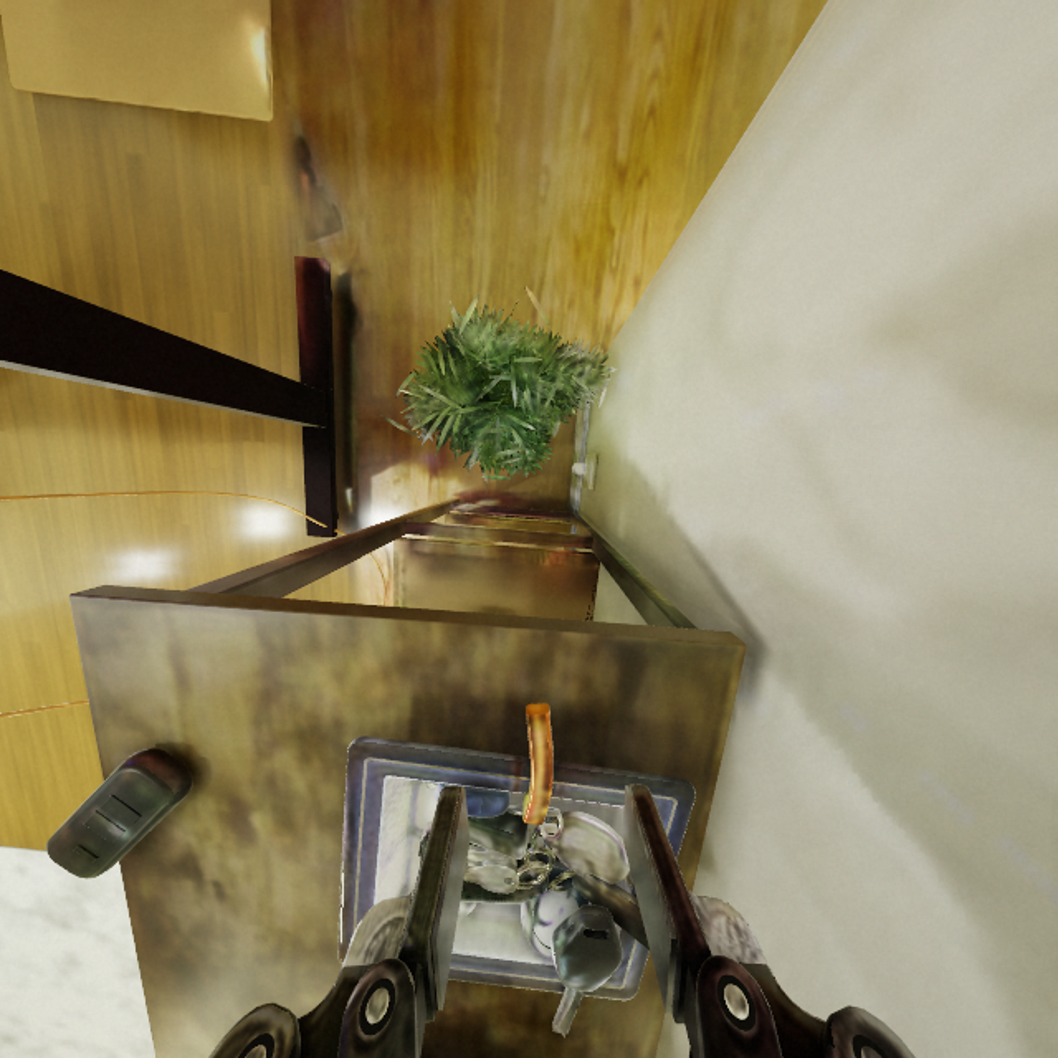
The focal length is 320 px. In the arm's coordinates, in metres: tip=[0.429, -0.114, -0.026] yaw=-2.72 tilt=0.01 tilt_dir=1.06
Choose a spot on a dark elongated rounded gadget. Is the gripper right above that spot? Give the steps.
Dark elongated rounded gadget: at (134, 784)
Where the gripper would land: (542, 735)
Gap right in the image ≈ -0.210 m
Gap up in the image ≈ -0.054 m
Image right, in the arm's axes = (cos(yaw), sin(yaw)) = (cos(-2.72), sin(-2.72)) = (-0.912, -0.409)
Image up, in the arm's axes = (-sin(yaw), cos(yaw)) = (0.409, -0.912)
Move = gap right * image right + gap up * image up = -0.210 * (-0.912, -0.409) + (-0.054) * (0.409, -0.912) = (0.169, 0.135) m
Target = tip + move = (0.429, -0.114) + (0.169, 0.135) = (0.598, 0.021) m
Distance to move = sqrt(0.169^2 + 0.135^2) = 0.216 m
Lined up (within 0.02 m)? 0.216 >= 0.02, so no
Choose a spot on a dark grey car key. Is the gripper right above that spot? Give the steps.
Dark grey car key: at (589, 966)
Where the gripper would land: (542, 735)
Gap right in the image ≈ 0.025 m
Gap up in the image ≈ -0.128 m
Image right, in the arm's axes = (cos(yaw), sin(yaw)) = (cos(-2.72), sin(-2.72)) = (-0.912, -0.409)
Image up, in the arm's axes = (-sin(yaw), cos(yaw)) = (0.409, -0.912)
Move = gap right * image right + gap up * image up = 0.025 * (-0.912, -0.409) + (-0.128) * (0.409, -0.912) = (-0.075, 0.107) m
Target = tip + move = (0.429, -0.114) + (-0.075, 0.107) = (0.354, -0.007) m
Distance to move = sqrt((-0.075)^2 + 0.107^2) = 0.131 m
Lined up (within 0.02 m)? 0.131 >= 0.02, so no
